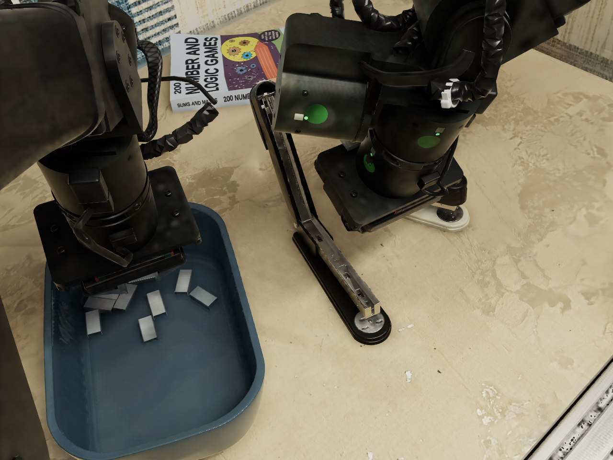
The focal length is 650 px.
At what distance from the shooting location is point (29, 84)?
216 mm

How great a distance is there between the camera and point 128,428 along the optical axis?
53.3cm

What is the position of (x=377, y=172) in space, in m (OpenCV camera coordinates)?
(0.051, -0.041, 0.463)

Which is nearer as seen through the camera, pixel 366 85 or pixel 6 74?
pixel 6 74

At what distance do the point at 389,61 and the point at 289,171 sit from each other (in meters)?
0.287

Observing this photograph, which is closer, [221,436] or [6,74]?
[6,74]

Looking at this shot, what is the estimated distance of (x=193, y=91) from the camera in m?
0.829

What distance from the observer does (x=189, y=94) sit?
826 mm

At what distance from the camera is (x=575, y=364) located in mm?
554

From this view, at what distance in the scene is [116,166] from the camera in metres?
0.355

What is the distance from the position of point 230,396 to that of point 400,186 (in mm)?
232

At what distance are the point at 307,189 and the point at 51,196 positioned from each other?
1.005 feet

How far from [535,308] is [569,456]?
0.140 m

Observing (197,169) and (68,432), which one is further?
(197,169)

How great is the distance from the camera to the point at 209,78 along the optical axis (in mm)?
846

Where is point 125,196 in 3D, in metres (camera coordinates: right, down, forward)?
(-0.107, -0.020, 0.383)

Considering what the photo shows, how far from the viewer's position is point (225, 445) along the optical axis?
19.58 inches
